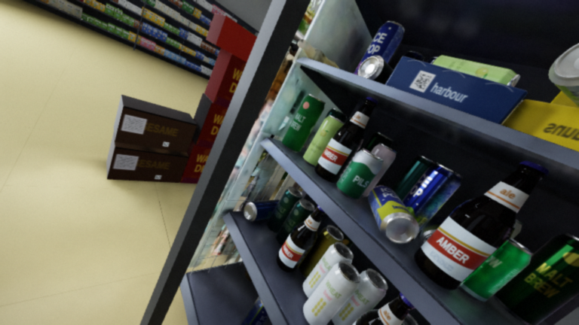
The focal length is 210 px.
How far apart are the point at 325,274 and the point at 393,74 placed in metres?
0.494

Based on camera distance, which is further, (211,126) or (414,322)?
(211,126)

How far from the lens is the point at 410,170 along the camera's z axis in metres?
0.569

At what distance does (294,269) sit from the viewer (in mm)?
605

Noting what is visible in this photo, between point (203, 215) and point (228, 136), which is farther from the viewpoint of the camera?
point (203, 215)

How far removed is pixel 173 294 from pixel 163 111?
1.171 meters

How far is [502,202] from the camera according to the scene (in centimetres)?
30.1

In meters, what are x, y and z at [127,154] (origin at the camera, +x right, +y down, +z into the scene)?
(-0.972, -0.047, 1.251)

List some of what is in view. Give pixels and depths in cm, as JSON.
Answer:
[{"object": "brown beer bottle", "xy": [442, 259], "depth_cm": 32.7}, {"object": "blue can", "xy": [446, 183], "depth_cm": 42.3}, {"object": "white beer can", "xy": [323, 299], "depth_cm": 47.8}, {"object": "dark brown box", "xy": [135, 128], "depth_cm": 125.4}]

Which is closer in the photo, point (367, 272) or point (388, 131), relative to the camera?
point (367, 272)

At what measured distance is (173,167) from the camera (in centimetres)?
146.5

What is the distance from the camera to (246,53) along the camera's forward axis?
138.6cm

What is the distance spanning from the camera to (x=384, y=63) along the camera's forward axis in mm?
466

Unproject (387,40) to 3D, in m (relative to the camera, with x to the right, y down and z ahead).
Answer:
(0.246, -0.309, 0.527)

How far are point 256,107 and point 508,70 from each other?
461 millimetres

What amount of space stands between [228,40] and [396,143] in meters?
1.164

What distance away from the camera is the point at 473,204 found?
322 millimetres

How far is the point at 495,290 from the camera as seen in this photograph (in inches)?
13.31
